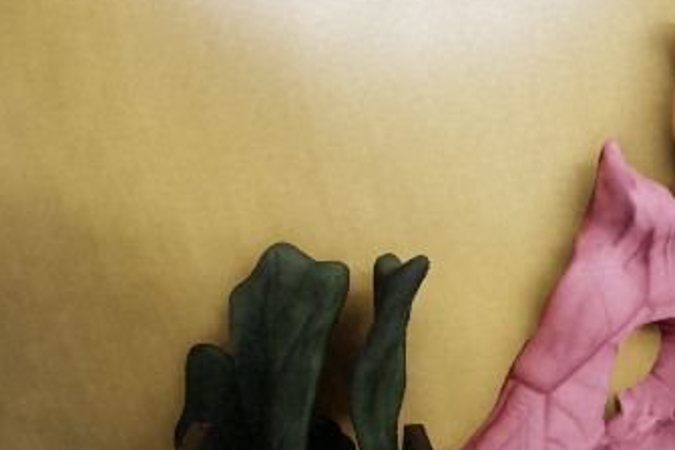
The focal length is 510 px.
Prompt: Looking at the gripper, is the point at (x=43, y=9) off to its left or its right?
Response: Left

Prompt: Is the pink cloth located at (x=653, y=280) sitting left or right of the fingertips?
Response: Right

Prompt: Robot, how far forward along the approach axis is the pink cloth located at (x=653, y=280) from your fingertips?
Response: 0.007 meters

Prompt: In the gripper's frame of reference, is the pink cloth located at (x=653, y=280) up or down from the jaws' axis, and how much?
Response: Up by 0.054 meters

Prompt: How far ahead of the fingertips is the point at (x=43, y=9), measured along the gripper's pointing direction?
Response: 0.047 meters

